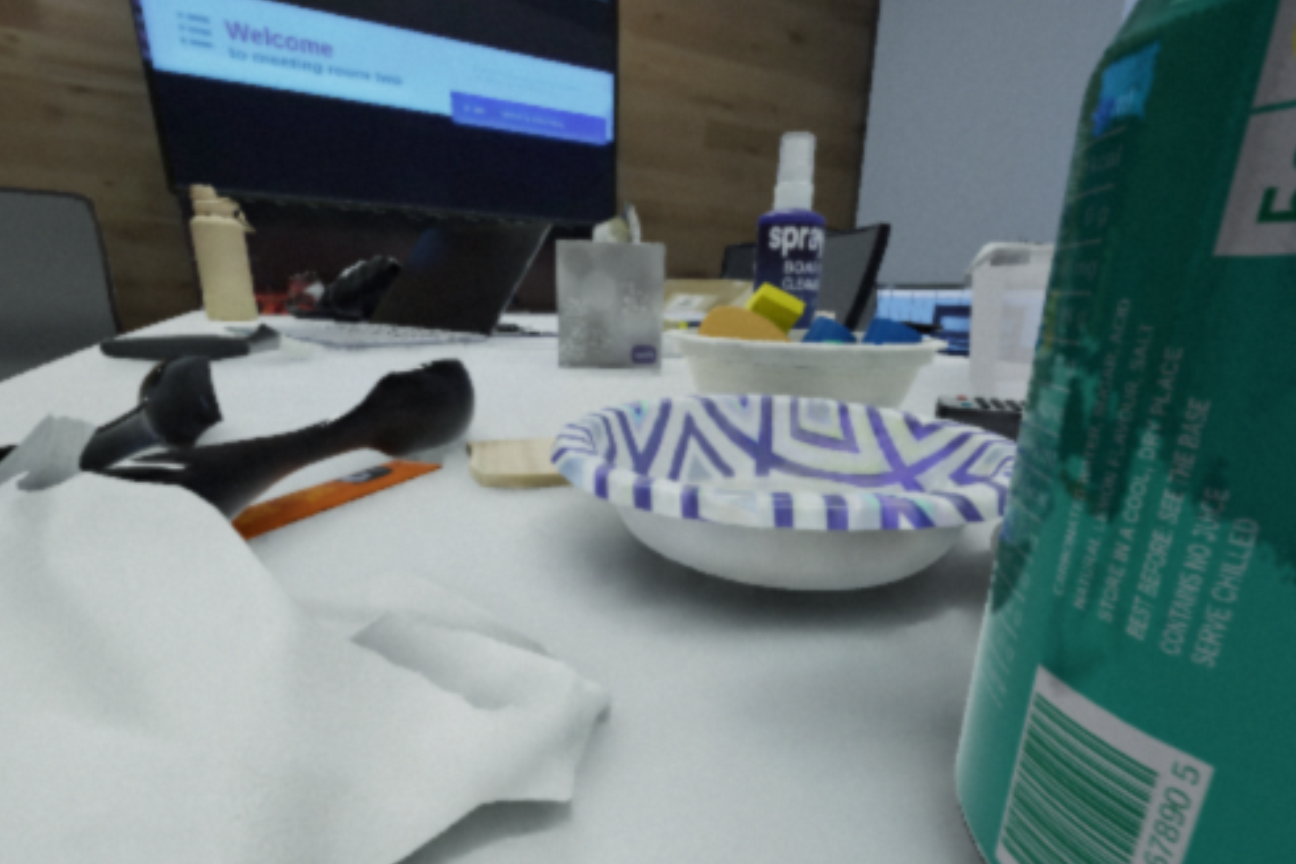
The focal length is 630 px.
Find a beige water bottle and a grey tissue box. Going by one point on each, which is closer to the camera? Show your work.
Beige water bottle: pixel (227, 301), depth ≈ 129.8 cm
Grey tissue box: pixel (604, 312), depth ≈ 67.4 cm
Comparison: 67.4 < 129.8
Closer: grey tissue box
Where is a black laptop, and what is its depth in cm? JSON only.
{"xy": [462, 304], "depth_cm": 101.2}
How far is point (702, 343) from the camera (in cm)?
31.5
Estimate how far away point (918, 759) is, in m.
0.12
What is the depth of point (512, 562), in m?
0.19
